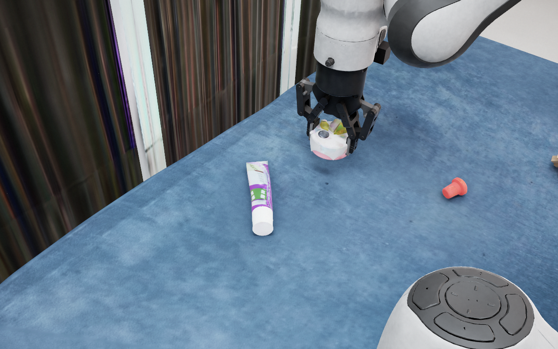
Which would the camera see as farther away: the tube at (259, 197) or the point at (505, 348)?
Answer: the tube at (259, 197)
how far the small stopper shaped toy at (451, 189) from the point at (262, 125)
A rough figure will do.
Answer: 36 centimeters
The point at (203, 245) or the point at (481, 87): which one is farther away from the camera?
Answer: the point at (481, 87)
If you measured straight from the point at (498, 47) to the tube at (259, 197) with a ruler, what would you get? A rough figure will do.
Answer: Just about 81 centimeters.
